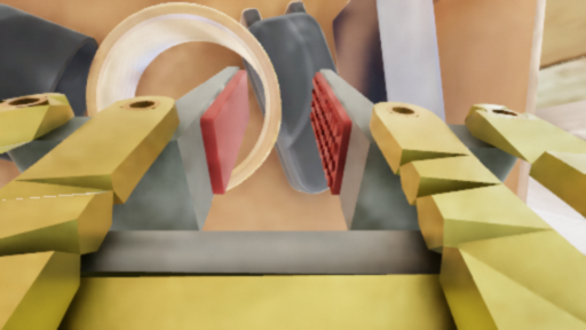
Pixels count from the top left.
Question: How far off is the tape roll at 125,42 from whoever took this picture?
Answer: 4.1 in

Question: Checking: how far is the spot at pixel 476,93 from my camera right now?
Answer: 6.0 in

Question: Checking: how far is the spot at pixel 475,50 from my camera right now?
Answer: 6.2 in

Question: Tell me the distance between the tape roll at 125,42 and the spot at pixel 418,57.
Answer: 6.0 in

Question: how far away is the spot at pixel 110,85 from the camera in this shot
Answer: 4.3 in

